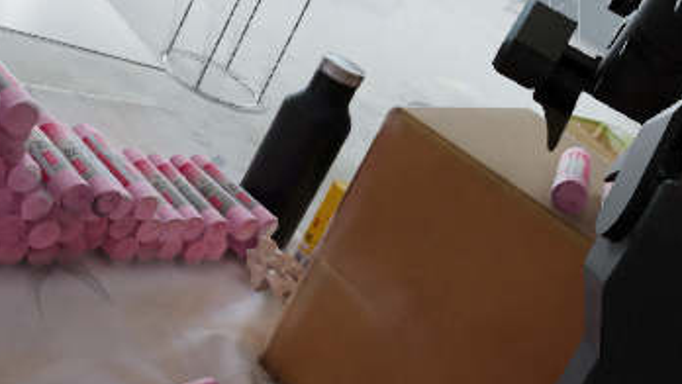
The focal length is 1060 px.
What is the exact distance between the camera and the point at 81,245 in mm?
911

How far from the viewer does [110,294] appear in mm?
906

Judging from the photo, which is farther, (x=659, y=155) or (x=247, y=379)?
(x=247, y=379)

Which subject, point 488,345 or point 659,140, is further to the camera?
point 488,345

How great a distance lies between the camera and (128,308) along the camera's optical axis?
0.901 meters

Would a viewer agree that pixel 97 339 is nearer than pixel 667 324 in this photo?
No

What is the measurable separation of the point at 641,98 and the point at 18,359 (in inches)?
18.48

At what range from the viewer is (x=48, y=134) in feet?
2.952

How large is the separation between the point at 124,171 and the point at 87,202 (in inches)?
4.25

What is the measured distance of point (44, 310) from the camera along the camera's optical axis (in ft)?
2.749

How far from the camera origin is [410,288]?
2.727 feet

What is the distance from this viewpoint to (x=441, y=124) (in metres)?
0.843

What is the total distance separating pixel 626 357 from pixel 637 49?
30.1cm

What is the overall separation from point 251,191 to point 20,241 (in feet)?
0.989

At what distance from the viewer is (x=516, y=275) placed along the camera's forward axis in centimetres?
78.6

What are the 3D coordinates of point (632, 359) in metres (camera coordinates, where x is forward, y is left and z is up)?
(0.416, -0.115, -0.066)

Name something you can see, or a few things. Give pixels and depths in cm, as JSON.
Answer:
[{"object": "black bottle", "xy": [296, 177], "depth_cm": 109.8}]

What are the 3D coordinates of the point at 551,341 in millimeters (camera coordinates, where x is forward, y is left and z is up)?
(775, -155, -110)
